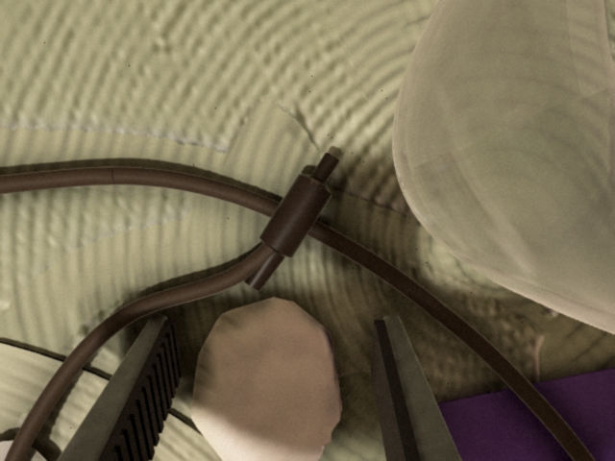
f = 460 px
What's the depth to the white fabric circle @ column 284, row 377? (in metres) Around 0.141 meters
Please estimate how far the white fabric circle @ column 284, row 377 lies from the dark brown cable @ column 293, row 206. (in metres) Around 0.053 meters
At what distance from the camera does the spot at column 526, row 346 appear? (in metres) Around 0.148 meters
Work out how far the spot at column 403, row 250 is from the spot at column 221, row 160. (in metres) Around 0.064 meters
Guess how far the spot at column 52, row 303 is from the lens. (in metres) Around 0.147 meters
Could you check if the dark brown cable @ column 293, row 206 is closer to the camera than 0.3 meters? Yes
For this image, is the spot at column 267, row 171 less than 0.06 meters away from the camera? No
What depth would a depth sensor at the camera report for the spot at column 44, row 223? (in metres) Around 0.146 meters
